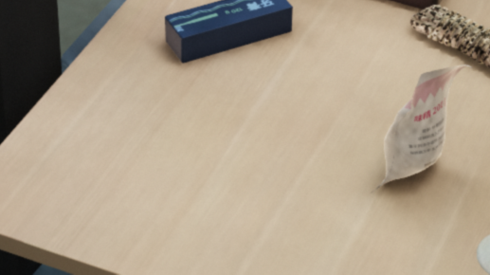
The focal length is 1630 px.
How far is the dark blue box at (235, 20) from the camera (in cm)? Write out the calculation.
Real size ≈ 16.5 cm
Endpoints: (166, 41), (291, 5)
Apparent size = √((291 − 166)² + (41 − 5)²) = 130 px
Depth = focal length × real size ÷ apparent size = 1630 × 16.5 ÷ 130 = 206.9 cm
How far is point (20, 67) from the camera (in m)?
2.217
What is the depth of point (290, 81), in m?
1.994
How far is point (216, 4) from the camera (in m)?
2.050
